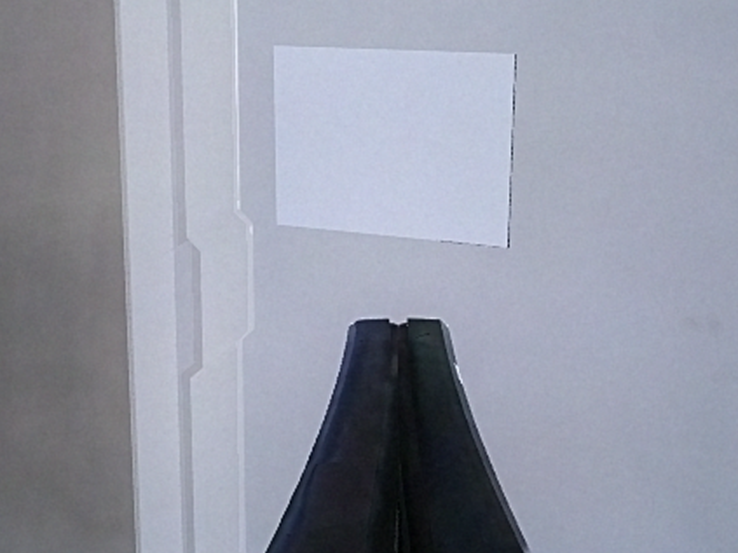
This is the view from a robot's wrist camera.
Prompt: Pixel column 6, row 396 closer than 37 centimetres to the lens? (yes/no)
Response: yes

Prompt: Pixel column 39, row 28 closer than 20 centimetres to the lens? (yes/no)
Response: yes

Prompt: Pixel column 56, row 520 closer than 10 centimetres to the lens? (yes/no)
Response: no

